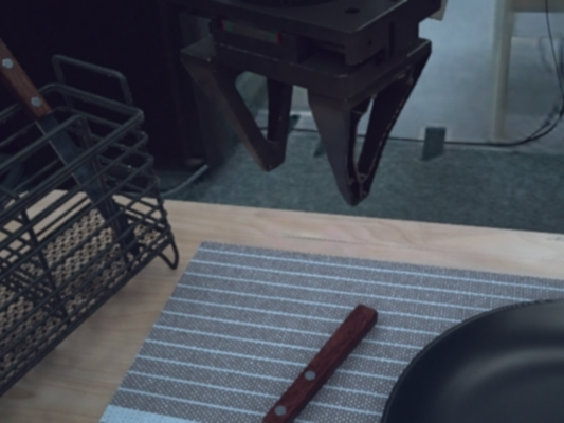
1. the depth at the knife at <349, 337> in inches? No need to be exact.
Around 17 inches
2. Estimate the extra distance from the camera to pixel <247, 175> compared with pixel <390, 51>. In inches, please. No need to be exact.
Around 59 inches
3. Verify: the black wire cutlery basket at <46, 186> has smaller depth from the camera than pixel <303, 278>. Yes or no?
Yes
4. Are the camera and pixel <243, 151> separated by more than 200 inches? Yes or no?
No
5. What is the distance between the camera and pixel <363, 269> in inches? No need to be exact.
Around 19 inches
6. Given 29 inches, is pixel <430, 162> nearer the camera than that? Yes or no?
No
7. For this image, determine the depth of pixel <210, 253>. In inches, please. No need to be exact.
Around 20 inches
